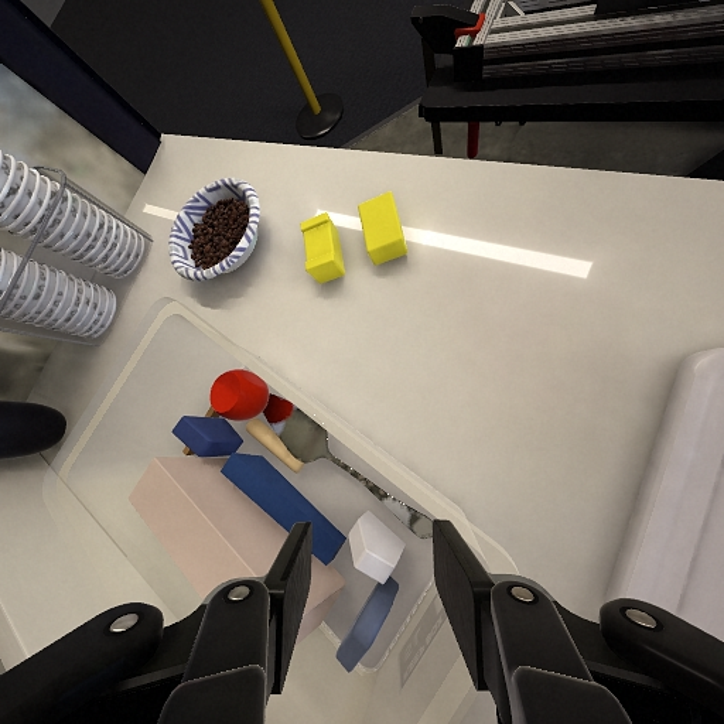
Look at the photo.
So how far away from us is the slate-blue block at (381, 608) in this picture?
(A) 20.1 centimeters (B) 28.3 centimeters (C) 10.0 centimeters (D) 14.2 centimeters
(A) 20.1 centimeters
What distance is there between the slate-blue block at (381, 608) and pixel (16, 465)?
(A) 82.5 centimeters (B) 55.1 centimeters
(B) 55.1 centimeters
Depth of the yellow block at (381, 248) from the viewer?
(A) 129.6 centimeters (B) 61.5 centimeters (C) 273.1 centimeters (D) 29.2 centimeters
(D) 29.2 centimeters
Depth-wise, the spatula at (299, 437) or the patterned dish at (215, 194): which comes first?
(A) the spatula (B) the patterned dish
(A) the spatula
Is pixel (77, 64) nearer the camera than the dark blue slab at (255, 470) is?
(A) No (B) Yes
(A) No
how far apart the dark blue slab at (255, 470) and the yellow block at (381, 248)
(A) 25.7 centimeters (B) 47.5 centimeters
(A) 25.7 centimeters
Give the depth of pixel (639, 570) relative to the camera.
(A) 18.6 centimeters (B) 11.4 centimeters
(A) 18.6 centimeters
